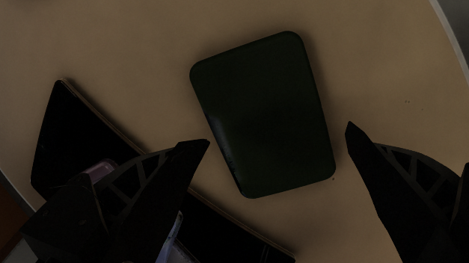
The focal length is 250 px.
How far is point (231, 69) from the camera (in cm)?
13.1
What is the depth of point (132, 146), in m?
0.156
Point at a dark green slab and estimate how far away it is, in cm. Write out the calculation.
Location: (253, 96)
Edges: (213, 135), (320, 100)
Span in the image = √((320 - 213)² + (135 - 100)²) = 113 px
Real span ≈ 6.4 cm
Depth = focal length · real span / span in the image = 250 · 6.4 / 113 = 14.2 cm
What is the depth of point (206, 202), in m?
0.170
